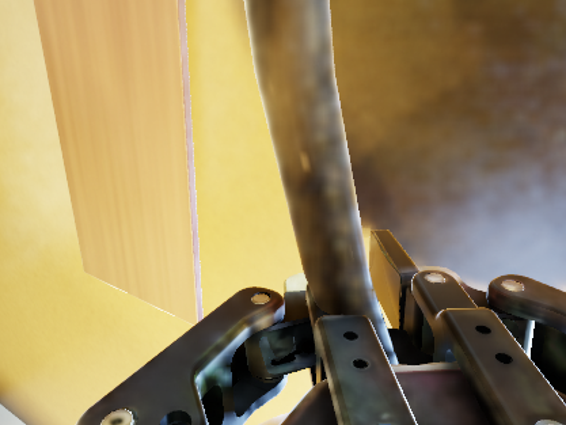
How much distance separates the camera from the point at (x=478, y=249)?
It's roughly 13.0 inches from the lens.
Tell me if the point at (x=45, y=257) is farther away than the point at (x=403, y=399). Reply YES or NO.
YES
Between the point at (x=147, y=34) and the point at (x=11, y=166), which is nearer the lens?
The point at (x=147, y=34) is nearer.
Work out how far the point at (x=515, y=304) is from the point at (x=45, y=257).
The distance is about 27.6 inches.
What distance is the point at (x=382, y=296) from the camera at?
Roughly 6.2 inches.
